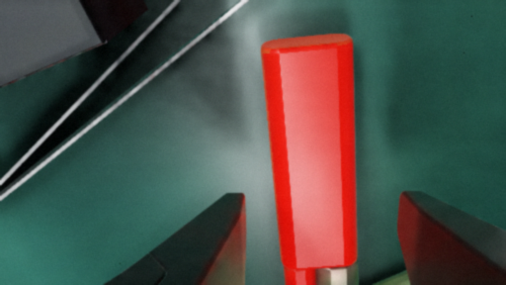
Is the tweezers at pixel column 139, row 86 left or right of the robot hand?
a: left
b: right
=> a
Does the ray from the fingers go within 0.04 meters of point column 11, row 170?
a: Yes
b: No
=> b
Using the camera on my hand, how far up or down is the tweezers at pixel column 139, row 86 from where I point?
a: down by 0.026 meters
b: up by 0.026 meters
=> b
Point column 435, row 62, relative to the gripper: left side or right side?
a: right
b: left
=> a
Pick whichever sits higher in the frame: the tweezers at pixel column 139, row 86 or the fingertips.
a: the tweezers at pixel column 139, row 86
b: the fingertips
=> a
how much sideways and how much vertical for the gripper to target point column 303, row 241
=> Left by 0.002 meters and down by 0.015 meters.
